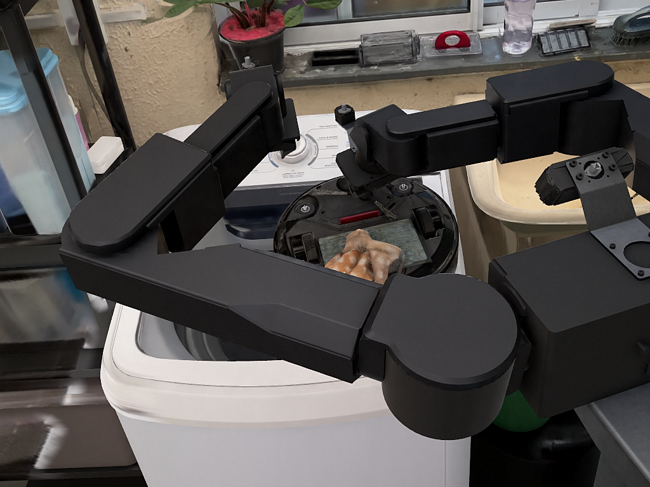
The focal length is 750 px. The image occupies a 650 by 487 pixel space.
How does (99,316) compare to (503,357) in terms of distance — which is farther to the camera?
(99,316)

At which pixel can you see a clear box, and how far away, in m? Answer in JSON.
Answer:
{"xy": [378, 51], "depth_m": 1.511}

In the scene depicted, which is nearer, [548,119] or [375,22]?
[548,119]

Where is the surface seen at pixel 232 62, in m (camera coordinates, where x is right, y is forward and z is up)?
(-0.198, 1.601, 0.388)

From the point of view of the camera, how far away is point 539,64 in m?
1.502

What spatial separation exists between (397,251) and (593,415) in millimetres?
474

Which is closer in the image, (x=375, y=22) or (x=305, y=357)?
(x=305, y=357)

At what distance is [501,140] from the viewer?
1033mm

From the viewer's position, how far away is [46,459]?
5.709 ft

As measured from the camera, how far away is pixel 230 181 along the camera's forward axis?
0.888 meters

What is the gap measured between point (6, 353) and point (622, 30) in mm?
1431

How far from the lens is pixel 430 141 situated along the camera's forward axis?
3.344 ft

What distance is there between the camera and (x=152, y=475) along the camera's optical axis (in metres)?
1.269

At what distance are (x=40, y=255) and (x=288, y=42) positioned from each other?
2.205 ft

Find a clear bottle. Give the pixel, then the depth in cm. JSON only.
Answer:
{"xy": [518, 21], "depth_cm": 145.3}

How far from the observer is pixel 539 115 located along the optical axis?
1.005 m

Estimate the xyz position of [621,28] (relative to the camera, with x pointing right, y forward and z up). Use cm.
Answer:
(58.5, 147.6, 42.5)

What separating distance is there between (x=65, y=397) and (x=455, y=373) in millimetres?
1161

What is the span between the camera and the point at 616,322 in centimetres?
65.3
